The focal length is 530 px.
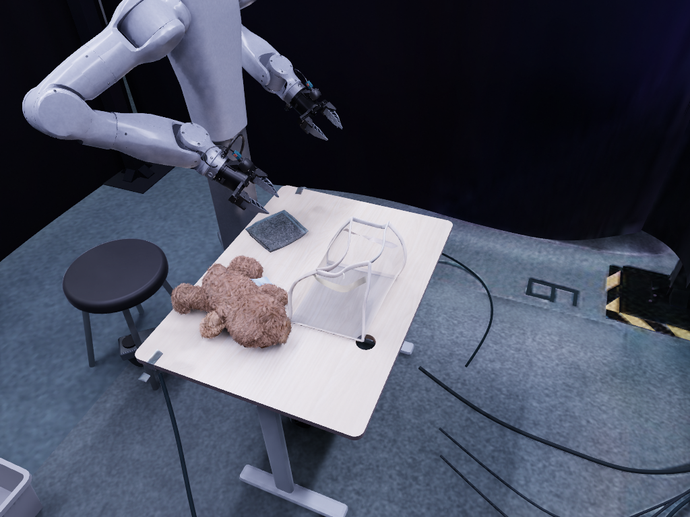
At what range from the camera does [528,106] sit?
2143 millimetres

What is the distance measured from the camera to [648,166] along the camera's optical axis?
2.024m

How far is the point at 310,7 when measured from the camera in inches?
88.67

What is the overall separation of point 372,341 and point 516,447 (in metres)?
0.627

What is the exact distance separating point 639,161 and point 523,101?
1.614 ft

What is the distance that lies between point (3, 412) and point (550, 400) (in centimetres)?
193.4

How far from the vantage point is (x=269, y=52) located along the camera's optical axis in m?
1.647

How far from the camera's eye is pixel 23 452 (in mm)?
1768

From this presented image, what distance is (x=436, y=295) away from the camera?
2.263 m

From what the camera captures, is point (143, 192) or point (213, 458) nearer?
point (213, 458)

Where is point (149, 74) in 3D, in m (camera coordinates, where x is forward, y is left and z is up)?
(2.790, 1.026, 0.969)

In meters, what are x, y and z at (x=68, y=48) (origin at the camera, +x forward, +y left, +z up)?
(2.586, 1.349, 1.023)

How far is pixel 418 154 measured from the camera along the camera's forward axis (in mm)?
2542

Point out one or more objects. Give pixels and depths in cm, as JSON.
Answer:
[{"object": "clear bag", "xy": [350, 286], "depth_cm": 126.1}, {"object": "grey folded cloth", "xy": [272, 239], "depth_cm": 160.0}, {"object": "brown teddy bear", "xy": [249, 325], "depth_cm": 121.1}]

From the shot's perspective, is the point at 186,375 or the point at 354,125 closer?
the point at 186,375

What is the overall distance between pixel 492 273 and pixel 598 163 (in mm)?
619

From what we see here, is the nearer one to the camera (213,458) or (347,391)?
(347,391)

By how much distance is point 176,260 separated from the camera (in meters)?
2.479
